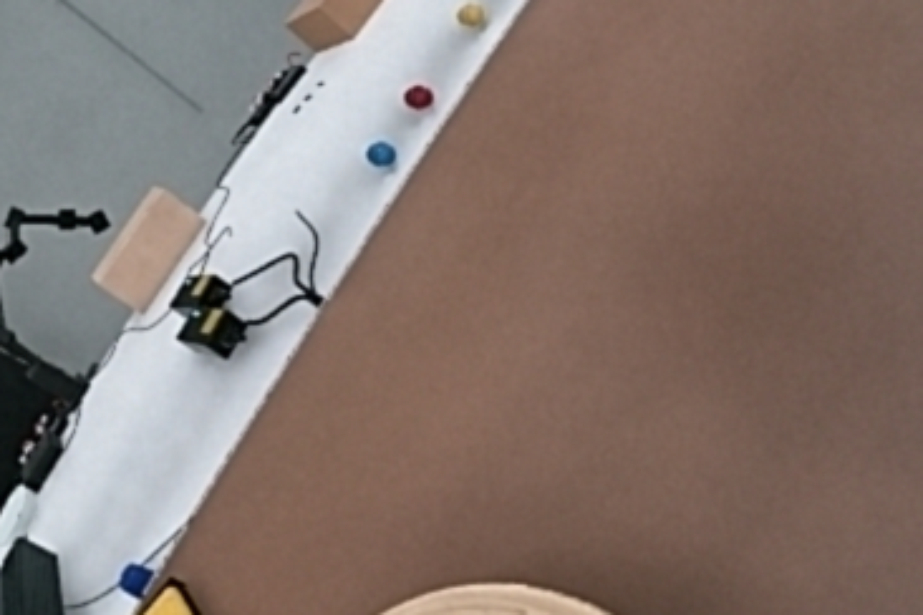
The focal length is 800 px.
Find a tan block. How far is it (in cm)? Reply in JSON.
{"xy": [162, 212], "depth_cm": 116.0}
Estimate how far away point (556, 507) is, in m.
0.402
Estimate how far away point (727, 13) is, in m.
0.529
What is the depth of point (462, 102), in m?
0.756
